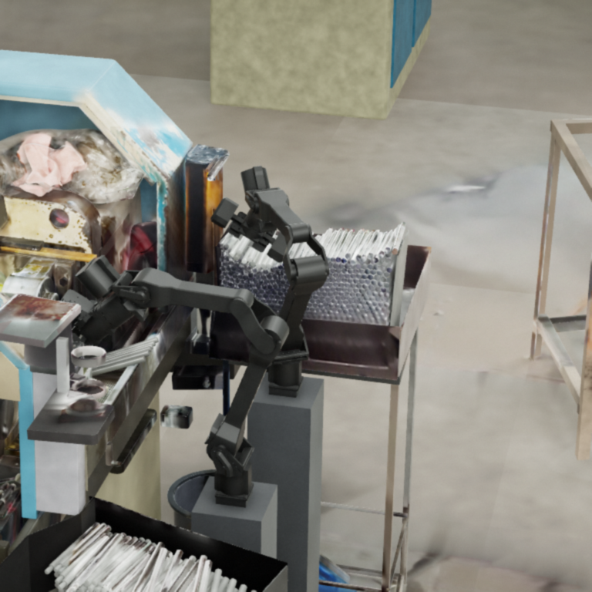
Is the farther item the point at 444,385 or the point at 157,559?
the point at 444,385

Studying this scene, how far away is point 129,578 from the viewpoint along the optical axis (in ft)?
11.600

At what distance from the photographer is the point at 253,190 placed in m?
4.239

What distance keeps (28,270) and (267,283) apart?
22.15 inches

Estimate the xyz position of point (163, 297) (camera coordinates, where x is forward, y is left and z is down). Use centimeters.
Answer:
(367.4, 24.9, 0.2)

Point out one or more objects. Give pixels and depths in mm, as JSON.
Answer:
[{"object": "rod", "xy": [147, 573], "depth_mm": 3531}, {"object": "metal tray stand", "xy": [346, 343], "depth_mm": 4432}, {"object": "pink cloth rag", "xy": [41, 158], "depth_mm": 4260}, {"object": "ring", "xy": [76, 354], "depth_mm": 3423}, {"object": "yellow-orange strip", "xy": [82, 256], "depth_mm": 4232}]

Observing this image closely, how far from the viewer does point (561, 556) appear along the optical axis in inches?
206.03

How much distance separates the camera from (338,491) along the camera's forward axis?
5511mm

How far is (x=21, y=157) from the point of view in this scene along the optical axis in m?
4.307

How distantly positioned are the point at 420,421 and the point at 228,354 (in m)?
1.496

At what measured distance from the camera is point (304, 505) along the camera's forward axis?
4.301 m

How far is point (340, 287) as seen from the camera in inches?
172.82

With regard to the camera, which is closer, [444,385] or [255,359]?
[255,359]

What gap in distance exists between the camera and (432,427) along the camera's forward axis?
5.847 m

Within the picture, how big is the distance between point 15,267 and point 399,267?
85.6cm

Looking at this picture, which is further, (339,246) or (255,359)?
(339,246)

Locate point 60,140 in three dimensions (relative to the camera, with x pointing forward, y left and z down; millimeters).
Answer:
(4317, 519, -342)

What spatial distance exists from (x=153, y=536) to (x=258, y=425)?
0.649 metres
